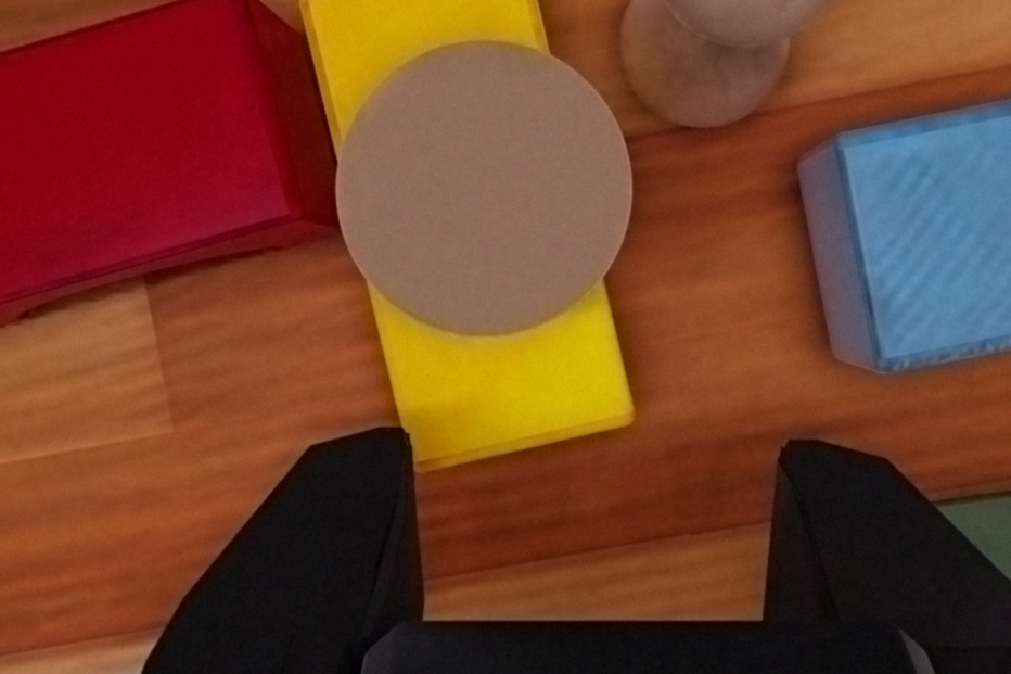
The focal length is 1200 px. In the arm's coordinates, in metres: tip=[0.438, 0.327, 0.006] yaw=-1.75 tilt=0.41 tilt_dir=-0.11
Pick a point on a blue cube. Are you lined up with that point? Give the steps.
Blue cube: pixel (1007, 191)
Where the gripper would land: (595, 459)
Offset right in the image ≈ 0.049 m
Offset up in the image ≈ 0.037 m
Image right, in the arm's axes = (cos(yaw), sin(yaw)) = (cos(-1.75), sin(-1.75)) = (-0.178, -0.984)
Image up, in the arm's axes = (-sin(yaw), cos(yaw)) = (0.984, -0.178)
Move = offset right × image right + offset up × image up = 0.049 × (-0.178, -0.984) + 0.037 × (0.984, -0.178) = (0.028, -0.055) m
New position = tip + move = (0.438, 0.327) + (0.028, -0.055) = (0.466, 0.272) m
Distance to move = √(0.028² + (-0.055)²) = 0.062 m
Lined up (within 0.02 m)? 0.062 ≥ 0.02, so no
